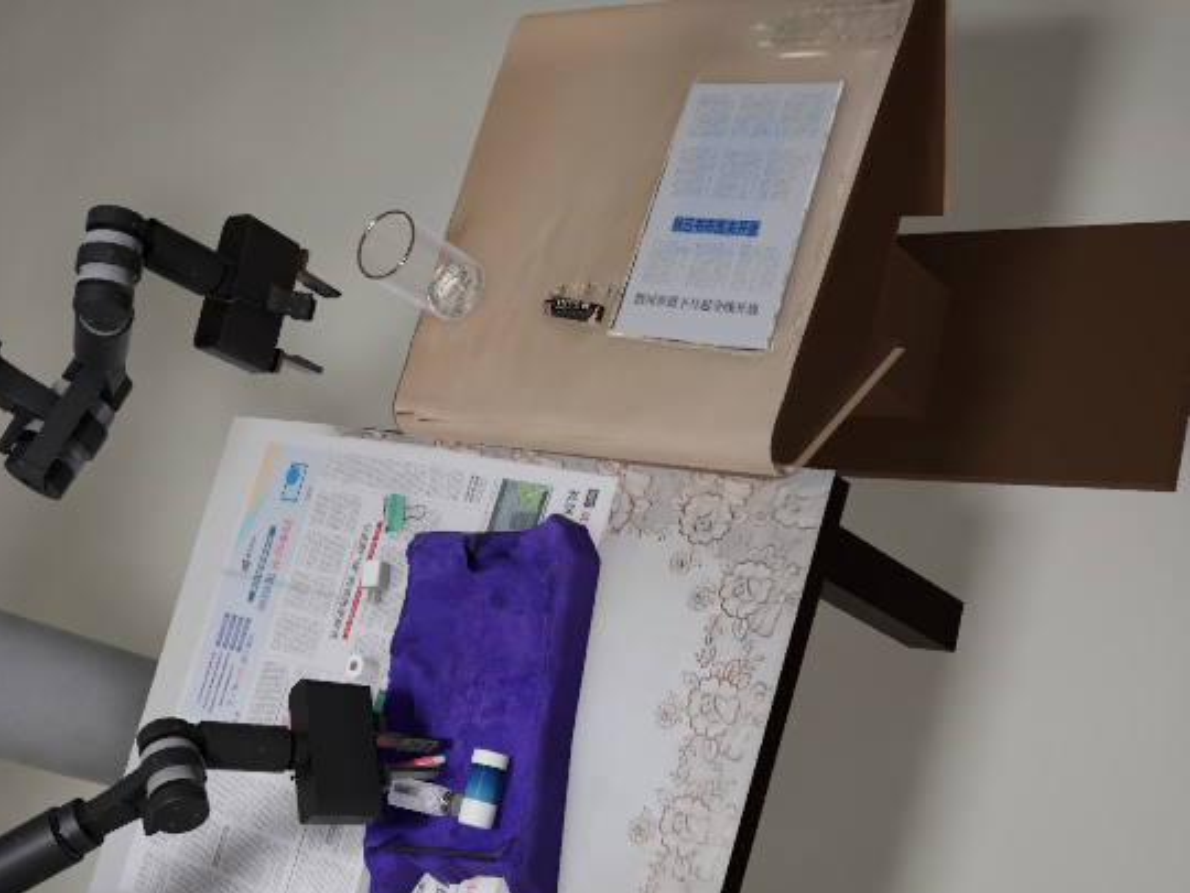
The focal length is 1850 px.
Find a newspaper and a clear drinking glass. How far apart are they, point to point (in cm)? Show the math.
Newspaper: at (688, 241), depth ≈ 190.8 cm
Clear drinking glass: at (448, 294), depth ≈ 204.5 cm
Difference in the image plane ≈ 25.3 cm
Depth difference = 204.5 − 190.8 = 13.7 cm
Total distance = √(difference in the image plane² + depth difference²) = √(25.3² + 13.7²) = 28.8 cm
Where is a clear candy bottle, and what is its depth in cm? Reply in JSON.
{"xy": [428, 801], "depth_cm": 192.8}
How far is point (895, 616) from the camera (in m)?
2.02
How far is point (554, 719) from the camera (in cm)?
187.0
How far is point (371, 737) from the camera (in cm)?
189.6
